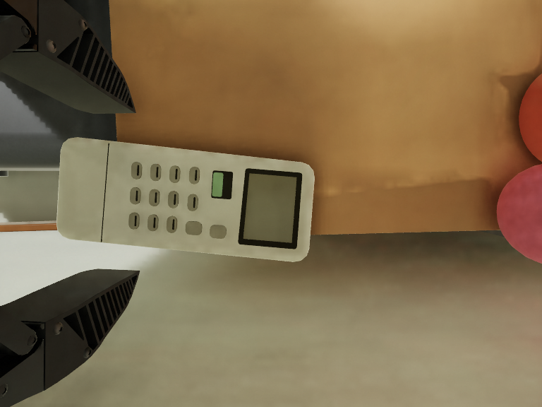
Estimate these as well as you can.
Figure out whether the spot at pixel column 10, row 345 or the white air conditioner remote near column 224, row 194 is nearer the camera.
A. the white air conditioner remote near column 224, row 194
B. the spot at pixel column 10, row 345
B.
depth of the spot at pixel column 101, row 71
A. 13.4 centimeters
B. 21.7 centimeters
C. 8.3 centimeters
A.
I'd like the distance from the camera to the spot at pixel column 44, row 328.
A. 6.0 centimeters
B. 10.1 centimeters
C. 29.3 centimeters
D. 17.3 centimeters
B.
